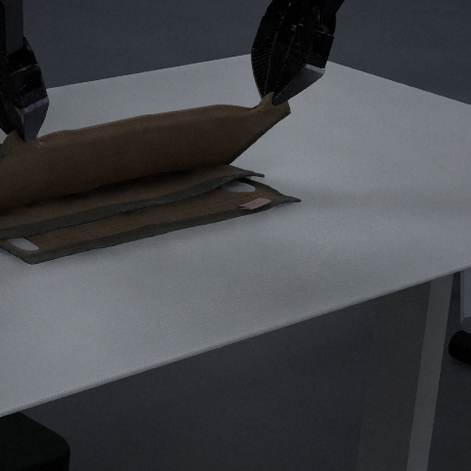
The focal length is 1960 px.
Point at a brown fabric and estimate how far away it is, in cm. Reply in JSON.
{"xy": [155, 168], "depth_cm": 180.1}
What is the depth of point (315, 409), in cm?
329.1
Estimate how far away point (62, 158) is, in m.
1.666
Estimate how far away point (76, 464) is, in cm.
301.3
